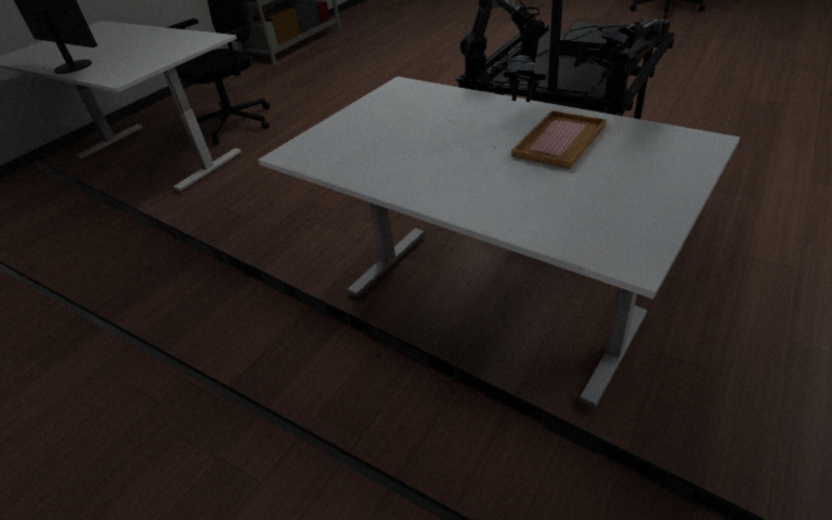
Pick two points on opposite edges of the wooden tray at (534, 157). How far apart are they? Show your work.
True span ≈ 20.0 cm
Opposite edges: (511, 152), (570, 165)
Span in pixels = √((570 - 511)² + (165 - 152)²) = 60 px
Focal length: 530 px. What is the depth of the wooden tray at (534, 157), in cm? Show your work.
Distance = focal length × true span / span in pixels = 530 × 20.0 / 60 = 176.7 cm
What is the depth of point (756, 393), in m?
1.838
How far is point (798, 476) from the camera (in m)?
1.610
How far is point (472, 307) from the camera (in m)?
2.299
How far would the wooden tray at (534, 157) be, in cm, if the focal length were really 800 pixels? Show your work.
Distance = focal length × true span / span in pixels = 800 × 20.0 / 60 = 266.7 cm
